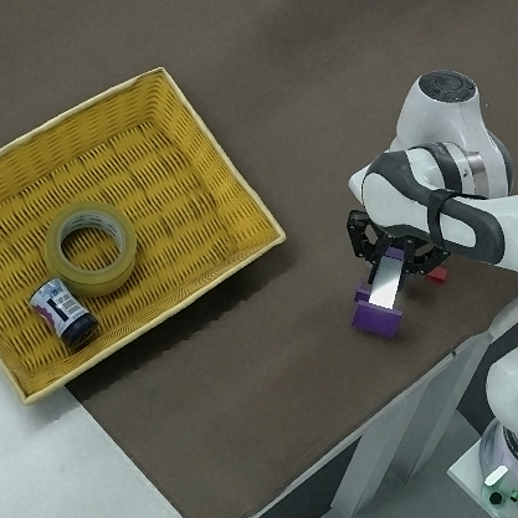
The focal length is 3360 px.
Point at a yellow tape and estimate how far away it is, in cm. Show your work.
Location: (63, 225)
Opposite edges: (90, 200), (90, 296)
Span in the image = 296 − 200 = 96 px
Physical span ≈ 12.0 cm
Depth = focal length × physical span ÷ span in the image = 3360 × 12.0 ÷ 96 = 420.0 cm
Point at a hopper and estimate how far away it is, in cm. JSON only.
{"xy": [378, 316], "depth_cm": 419.2}
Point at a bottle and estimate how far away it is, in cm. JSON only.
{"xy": [66, 306], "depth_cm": 413.0}
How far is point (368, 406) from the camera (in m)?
4.204
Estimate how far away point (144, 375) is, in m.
4.169
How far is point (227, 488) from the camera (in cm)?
413.1
